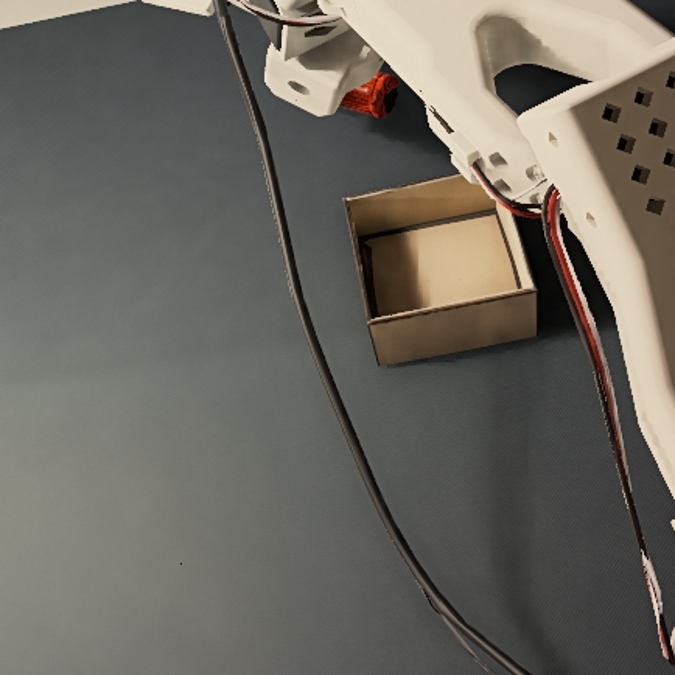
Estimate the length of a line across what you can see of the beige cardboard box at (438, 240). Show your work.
Real span ≈ 7.3 cm
Edge pixels: (426, 179), (461, 351)
Span in the image = √((461 - 426)² + (351 - 179)²) = 176 px
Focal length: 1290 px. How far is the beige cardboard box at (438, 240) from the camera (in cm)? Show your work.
Distance = focal length · real span / span in the image = 1290 · 7.3 / 176 = 53.5 cm
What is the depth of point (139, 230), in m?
0.60
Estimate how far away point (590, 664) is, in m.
0.43
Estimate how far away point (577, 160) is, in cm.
29.2
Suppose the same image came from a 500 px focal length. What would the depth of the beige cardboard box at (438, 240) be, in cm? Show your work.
Distance = focal length · real span / span in the image = 500 · 7.3 / 176 = 20.7 cm
